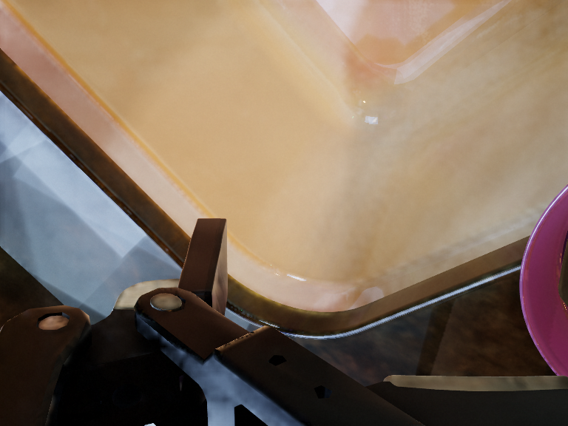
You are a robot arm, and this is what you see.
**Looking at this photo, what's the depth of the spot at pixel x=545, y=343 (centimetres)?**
29.2 cm

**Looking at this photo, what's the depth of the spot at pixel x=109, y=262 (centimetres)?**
43.3 cm

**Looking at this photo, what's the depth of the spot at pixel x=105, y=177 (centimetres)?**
39.3 cm

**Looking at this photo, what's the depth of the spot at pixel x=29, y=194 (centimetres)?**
42.5 cm

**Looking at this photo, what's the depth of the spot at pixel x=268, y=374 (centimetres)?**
8.9 cm

